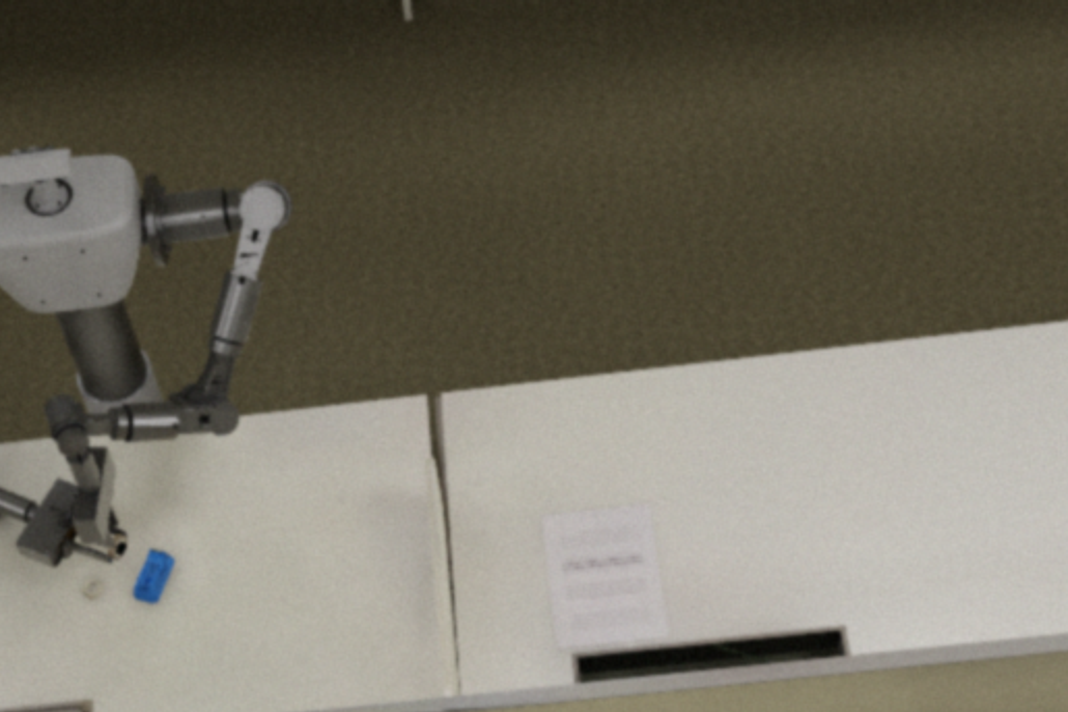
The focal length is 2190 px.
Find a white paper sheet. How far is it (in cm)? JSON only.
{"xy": [589, 605], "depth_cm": 418.1}
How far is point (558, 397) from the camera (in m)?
4.444
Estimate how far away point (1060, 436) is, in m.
4.231
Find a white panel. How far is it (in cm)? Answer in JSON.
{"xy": [444, 646], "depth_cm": 395.1}
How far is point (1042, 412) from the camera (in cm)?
426.6
